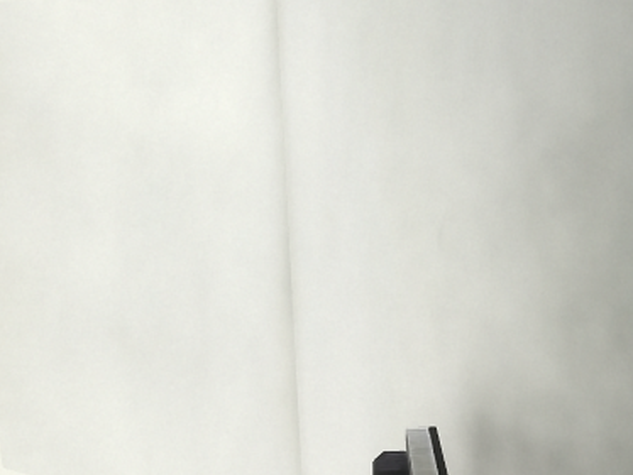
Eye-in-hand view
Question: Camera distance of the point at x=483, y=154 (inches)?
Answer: 5.8 inches

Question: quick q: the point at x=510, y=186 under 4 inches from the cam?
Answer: no

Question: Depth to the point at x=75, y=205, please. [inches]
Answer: 13.6 inches

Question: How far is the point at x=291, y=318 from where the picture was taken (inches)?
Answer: 11.7 inches

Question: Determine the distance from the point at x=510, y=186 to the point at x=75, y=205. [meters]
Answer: 0.251 meters

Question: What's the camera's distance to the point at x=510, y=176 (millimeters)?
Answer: 139 millimeters

